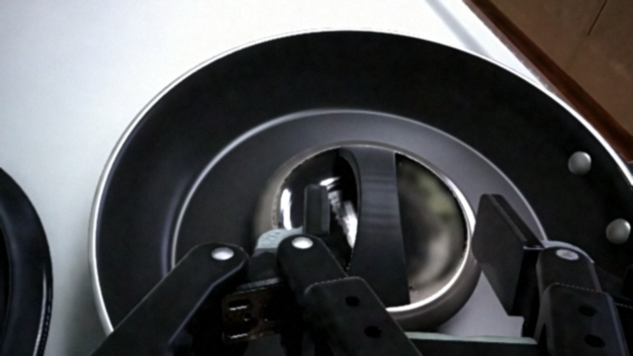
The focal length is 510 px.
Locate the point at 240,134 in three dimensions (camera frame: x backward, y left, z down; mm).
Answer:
(-249, 37, -21)

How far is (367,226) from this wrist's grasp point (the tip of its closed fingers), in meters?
0.015

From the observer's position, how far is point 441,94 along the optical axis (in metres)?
0.260

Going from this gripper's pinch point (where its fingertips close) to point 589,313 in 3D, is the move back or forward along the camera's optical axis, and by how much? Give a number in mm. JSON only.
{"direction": "back", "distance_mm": 77}

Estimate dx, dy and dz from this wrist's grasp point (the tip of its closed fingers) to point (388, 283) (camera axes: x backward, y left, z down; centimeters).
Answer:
(-0.7, 0.3, 2.5)

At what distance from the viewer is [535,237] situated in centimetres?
13.5

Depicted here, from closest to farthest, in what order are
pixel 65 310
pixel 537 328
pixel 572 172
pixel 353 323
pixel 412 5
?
pixel 353 323 < pixel 537 328 < pixel 65 310 < pixel 572 172 < pixel 412 5

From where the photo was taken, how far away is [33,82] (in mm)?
287

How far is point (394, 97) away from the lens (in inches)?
10.47

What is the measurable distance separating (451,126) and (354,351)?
0.197 m

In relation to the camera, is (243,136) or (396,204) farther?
(243,136)

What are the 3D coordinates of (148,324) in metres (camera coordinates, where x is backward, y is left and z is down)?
(-0.091, 0.030, 0.026)

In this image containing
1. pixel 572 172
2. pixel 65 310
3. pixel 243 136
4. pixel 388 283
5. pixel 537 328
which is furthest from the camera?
pixel 243 136

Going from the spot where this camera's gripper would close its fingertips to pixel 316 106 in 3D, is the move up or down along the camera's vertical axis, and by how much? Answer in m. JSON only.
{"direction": "up", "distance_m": 0.049}

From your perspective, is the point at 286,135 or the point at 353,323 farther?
the point at 286,135

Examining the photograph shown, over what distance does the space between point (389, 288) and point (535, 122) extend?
0.382ft

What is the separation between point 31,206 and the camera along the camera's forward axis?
0.230m

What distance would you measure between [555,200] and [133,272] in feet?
0.592

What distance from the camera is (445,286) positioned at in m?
0.186

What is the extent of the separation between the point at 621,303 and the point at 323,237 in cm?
7.0

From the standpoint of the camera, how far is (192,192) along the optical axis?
0.227m

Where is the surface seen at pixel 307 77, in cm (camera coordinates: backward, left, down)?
(-26.0, 0.5, -5.1)

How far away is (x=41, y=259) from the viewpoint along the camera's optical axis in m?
0.212

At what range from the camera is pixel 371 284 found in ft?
0.582

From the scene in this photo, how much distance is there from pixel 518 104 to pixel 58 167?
0.734ft

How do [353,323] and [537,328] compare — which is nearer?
[353,323]
